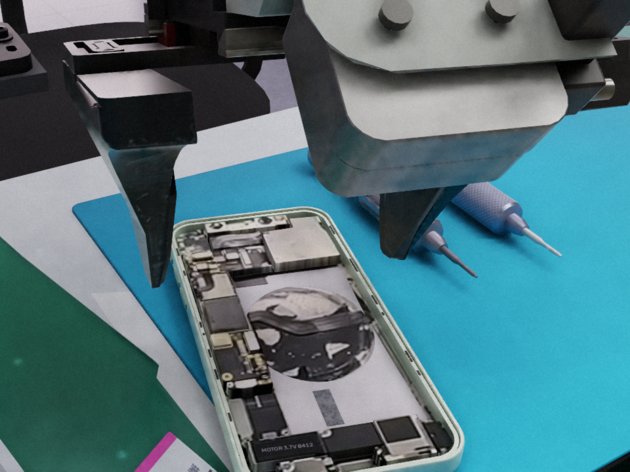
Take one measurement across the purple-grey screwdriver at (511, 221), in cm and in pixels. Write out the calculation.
Physical size ≈ 1.4 cm
Endpoints: (502, 234), (521, 207)
Size in pixels = √((521 - 502)² + (234 - 207)²) = 33 px
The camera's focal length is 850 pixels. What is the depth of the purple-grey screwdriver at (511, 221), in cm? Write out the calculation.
Distance = focal length · physical size / size in pixels = 850 · 1.4 / 33 = 36.1 cm
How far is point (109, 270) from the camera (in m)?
0.35
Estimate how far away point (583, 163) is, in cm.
41.8
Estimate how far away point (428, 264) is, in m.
0.35
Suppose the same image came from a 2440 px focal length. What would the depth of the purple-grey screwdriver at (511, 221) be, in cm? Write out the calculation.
Distance = focal length · physical size / size in pixels = 2440 · 1.4 / 33 = 103.5 cm
